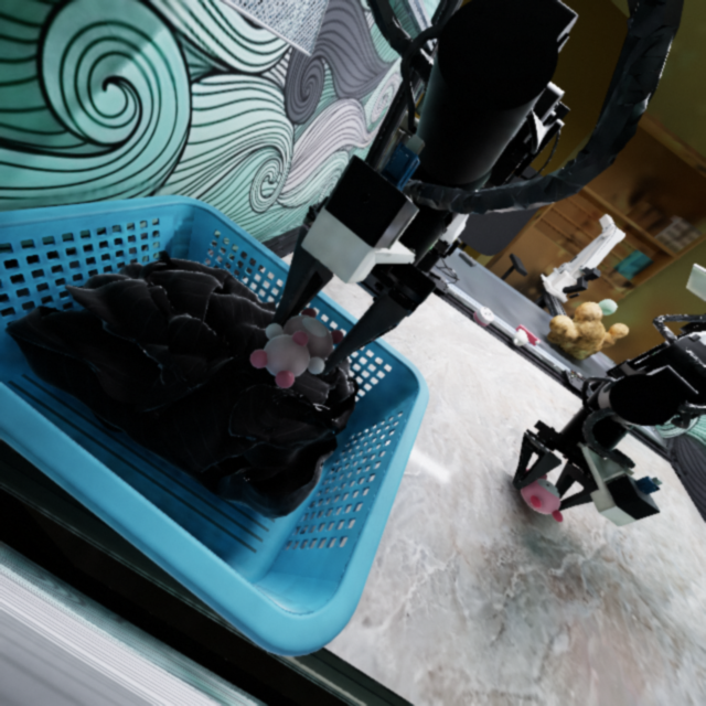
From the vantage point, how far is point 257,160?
46.4 centimetres

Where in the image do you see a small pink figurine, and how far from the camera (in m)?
(549, 501), 0.409 m

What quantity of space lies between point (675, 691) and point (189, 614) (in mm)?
913

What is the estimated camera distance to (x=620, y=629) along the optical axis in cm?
37.4

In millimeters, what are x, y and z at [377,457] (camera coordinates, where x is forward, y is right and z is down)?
(260, 22, 92)

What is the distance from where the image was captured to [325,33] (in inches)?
16.76

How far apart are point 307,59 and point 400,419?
1.697 feet

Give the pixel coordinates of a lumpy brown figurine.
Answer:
(577, 338)

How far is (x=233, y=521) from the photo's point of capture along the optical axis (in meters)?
0.250

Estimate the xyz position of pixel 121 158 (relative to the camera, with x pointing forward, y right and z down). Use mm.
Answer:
(278, -217, -183)

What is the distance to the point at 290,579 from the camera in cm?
20.5

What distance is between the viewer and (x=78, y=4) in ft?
0.639

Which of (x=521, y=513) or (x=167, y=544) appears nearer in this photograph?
(x=167, y=544)

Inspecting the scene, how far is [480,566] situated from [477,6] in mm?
461

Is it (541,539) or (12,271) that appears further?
(541,539)

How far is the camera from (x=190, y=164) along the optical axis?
35.3 cm

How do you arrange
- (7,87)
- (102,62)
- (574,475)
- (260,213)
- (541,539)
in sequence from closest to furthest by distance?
(7,87) < (102,62) < (541,539) < (574,475) < (260,213)

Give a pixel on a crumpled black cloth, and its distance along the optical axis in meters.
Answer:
[164,340], 0.224 meters

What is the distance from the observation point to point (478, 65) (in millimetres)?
140

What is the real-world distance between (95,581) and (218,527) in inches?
24.57
